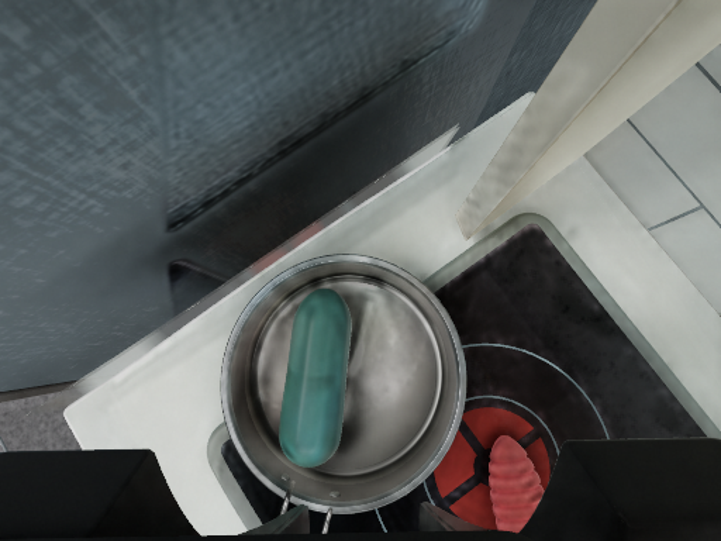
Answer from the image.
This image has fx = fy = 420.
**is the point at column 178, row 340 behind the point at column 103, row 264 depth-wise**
No

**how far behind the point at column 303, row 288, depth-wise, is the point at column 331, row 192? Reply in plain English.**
Measured from the camera, the point at column 331, row 192 sits behind the point at column 303, row 288 by 21.4 cm.

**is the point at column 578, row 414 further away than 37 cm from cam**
No

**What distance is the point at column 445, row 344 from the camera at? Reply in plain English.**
The scene depth at the point at column 445, row 344 is 18.1 cm.

